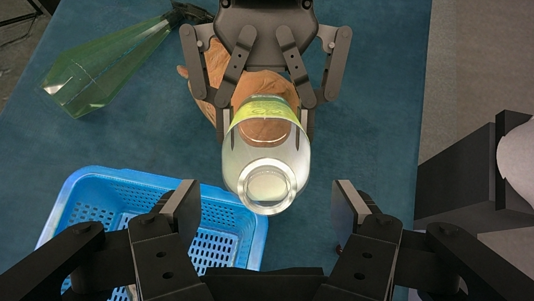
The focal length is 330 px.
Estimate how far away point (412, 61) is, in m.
0.600
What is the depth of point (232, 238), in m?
0.486
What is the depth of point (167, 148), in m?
0.538
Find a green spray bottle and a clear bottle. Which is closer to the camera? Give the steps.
Green spray bottle: at (98, 73), depth ≈ 50.6 cm
Clear bottle: at (257, 165), depth ≈ 17.1 cm
Depths: 17.1 < 50.6
Closer to the camera: clear bottle
